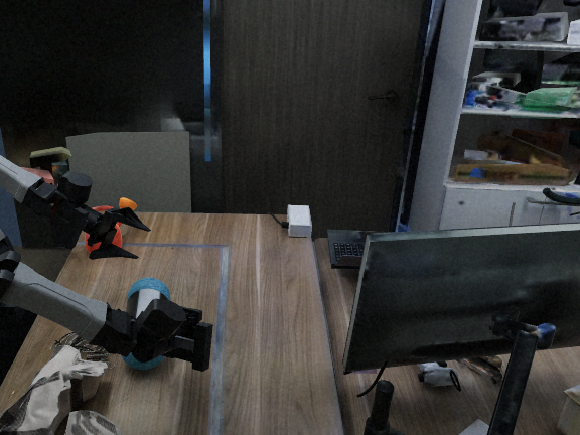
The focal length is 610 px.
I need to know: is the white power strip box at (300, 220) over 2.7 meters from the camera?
No.
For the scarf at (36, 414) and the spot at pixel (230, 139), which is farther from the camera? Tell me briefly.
I think the spot at pixel (230, 139).
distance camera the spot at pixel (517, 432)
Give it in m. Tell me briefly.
About 1.4 meters from the camera.
